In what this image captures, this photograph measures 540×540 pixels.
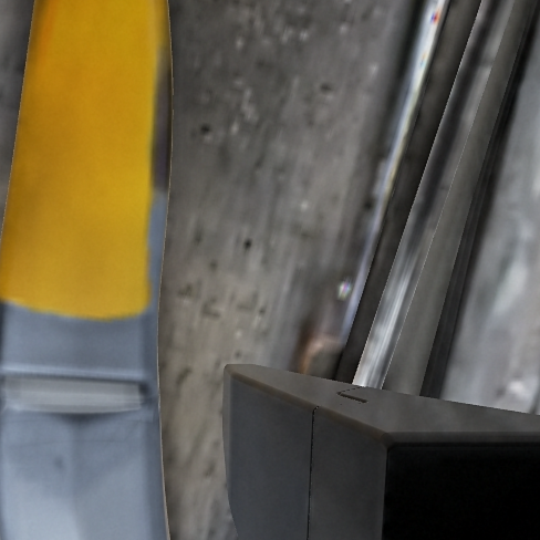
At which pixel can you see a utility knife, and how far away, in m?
[108,483], 0.165 m

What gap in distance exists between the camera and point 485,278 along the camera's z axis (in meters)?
0.17

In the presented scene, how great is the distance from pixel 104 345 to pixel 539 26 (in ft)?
0.24

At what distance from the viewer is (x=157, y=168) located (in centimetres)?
15.3

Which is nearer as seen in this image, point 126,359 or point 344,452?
point 344,452

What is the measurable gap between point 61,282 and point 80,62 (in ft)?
0.10

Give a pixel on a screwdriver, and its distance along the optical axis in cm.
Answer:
[377, 353], 17.1 cm

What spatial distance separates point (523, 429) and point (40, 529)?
0.10 metres

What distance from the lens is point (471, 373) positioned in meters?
0.17

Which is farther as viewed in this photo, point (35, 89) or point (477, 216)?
point (477, 216)

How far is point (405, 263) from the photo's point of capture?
0.17 metres

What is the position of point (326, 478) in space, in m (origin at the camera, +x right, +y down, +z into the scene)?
(0.005, 0.018, 0.101)

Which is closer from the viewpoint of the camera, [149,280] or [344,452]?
[344,452]

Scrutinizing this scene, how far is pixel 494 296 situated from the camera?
0.556 feet

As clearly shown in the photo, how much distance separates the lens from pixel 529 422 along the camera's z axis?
3.71 inches

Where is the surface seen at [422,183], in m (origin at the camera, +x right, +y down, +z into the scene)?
(0.021, -0.012, 0.166)

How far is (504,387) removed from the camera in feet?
0.57

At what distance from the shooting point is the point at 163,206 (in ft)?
0.51
